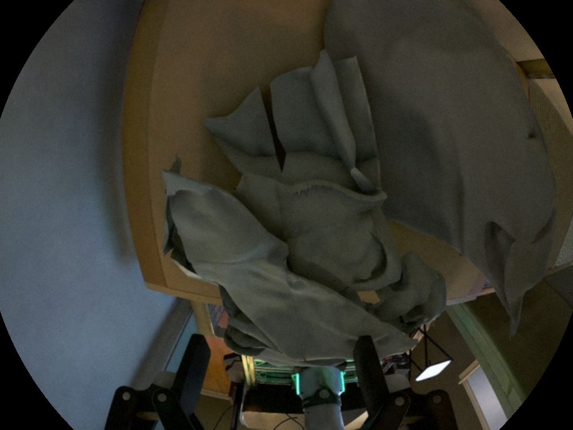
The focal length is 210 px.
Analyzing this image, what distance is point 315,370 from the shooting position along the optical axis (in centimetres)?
52.0

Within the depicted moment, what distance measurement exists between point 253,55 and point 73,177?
0.243m

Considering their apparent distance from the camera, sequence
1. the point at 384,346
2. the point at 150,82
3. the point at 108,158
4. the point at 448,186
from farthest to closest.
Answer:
the point at 108,158 → the point at 150,82 → the point at 448,186 → the point at 384,346

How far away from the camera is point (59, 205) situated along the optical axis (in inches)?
5.16

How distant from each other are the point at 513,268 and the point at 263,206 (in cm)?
19.4

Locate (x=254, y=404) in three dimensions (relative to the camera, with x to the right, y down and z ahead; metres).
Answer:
(-0.118, 0.708, 0.545)

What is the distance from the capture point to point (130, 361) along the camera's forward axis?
0.750 feet

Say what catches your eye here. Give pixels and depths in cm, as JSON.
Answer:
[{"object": "light grey cloth", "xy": [313, 118], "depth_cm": 14.8}, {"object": "white rectangular panel", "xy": [426, 372], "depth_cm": 103.2}]

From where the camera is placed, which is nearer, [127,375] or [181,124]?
[181,124]

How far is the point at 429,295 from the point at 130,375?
45.8cm

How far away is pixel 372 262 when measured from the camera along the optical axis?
0.127 metres

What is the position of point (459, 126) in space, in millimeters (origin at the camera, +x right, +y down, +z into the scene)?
(126, -65, 105)

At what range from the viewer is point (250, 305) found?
146 mm

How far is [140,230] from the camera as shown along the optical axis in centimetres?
22.3

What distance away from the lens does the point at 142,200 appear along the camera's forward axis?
0.209 m

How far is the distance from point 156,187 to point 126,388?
0.203 meters

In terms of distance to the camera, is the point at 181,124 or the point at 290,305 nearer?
the point at 290,305

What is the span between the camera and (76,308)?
5.70 inches
